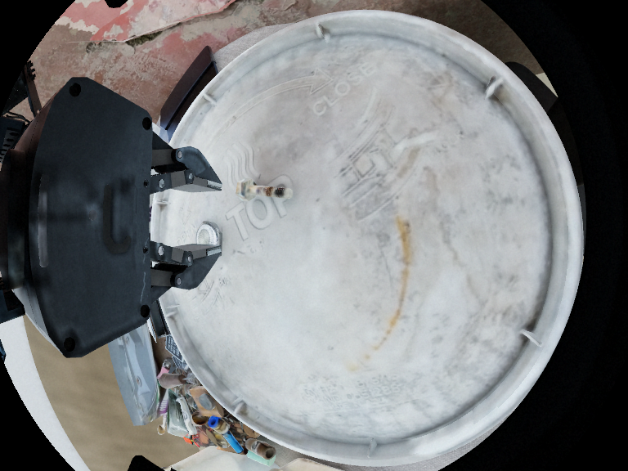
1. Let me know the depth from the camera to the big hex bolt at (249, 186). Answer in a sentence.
From where the picture was taken, the big hex bolt at (249, 186) is about 0.190 m away.
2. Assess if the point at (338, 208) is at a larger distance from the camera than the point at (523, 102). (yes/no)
yes
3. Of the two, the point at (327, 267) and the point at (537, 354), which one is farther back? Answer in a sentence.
Depth comparison of the point at (327, 267) and the point at (537, 354): the farther is the point at (327, 267).
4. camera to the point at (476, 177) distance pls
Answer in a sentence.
Along the camera's viewing axis, the point at (476, 177) is 0.112 m out.
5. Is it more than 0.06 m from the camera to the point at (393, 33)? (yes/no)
yes
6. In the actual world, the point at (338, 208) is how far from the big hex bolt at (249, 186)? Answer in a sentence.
The point at (338, 208) and the big hex bolt at (249, 186) sit about 0.080 m from each other.
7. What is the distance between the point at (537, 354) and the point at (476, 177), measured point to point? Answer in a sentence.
Measured in 3D, the distance from the point at (537, 354) to the point at (476, 177) is 0.114 m.
